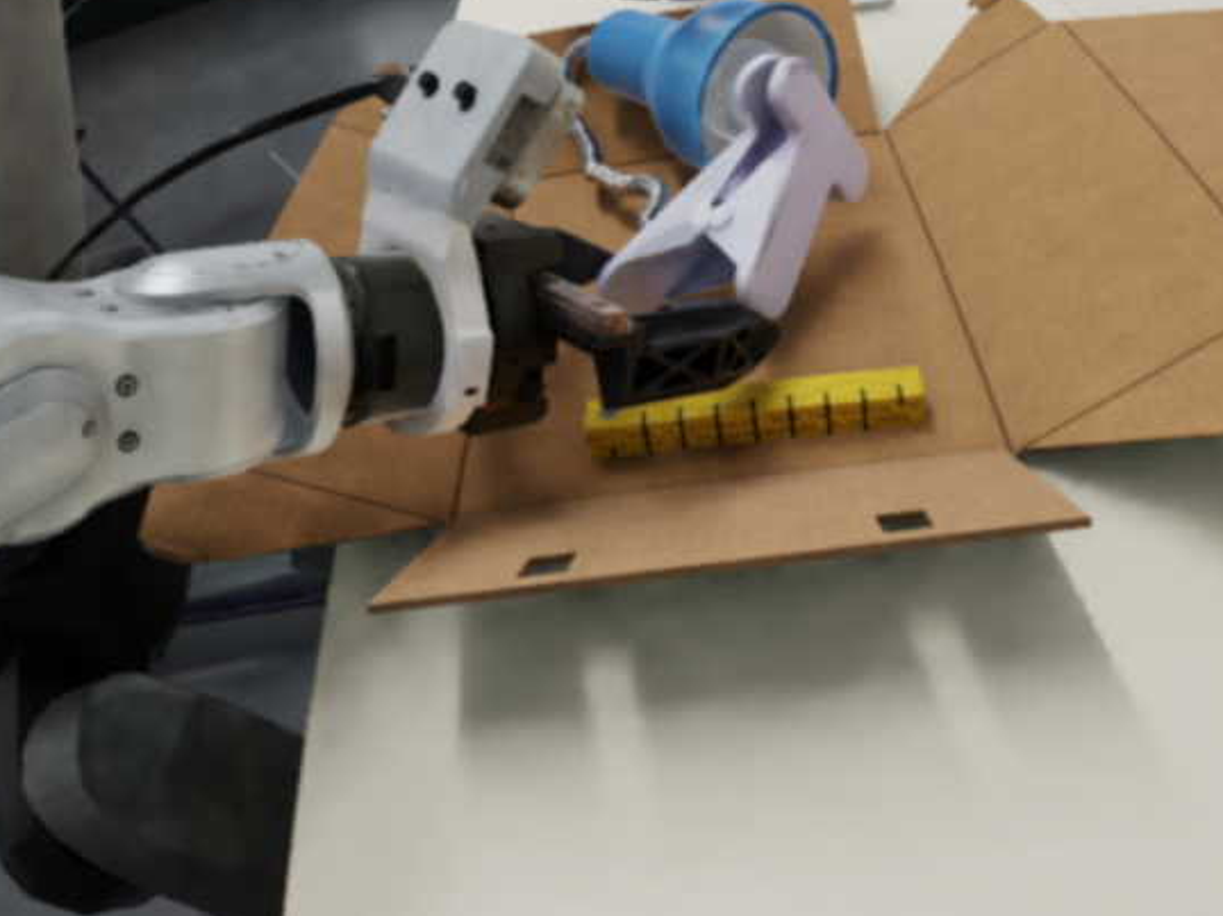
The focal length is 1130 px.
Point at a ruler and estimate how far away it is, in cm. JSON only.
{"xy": [880, 403], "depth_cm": 36.1}
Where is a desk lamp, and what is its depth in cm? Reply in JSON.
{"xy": [771, 117], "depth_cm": 40.1}
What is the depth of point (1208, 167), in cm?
36.7
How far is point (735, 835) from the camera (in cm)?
27.6
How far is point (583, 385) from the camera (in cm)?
40.9
